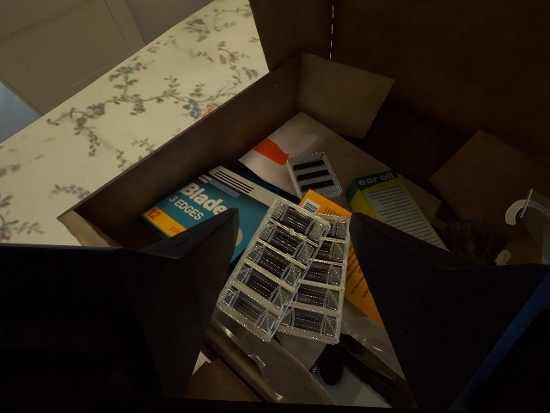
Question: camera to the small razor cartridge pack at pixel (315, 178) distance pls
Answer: 219 millimetres

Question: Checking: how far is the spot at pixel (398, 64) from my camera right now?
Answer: 233 millimetres

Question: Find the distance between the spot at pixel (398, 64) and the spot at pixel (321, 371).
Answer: 296 millimetres

